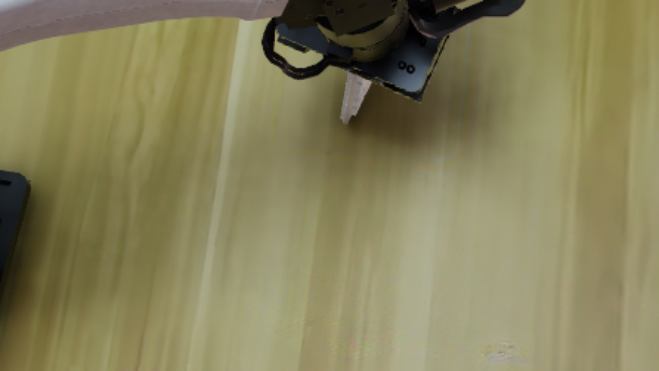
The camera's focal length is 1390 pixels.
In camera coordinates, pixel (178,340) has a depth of 1.041 metres.
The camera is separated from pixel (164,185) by 1.082 metres.
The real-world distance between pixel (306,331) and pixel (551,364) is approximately 0.181 metres.
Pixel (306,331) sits 1.034 metres from the camera.
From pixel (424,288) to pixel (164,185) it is 0.218 metres.
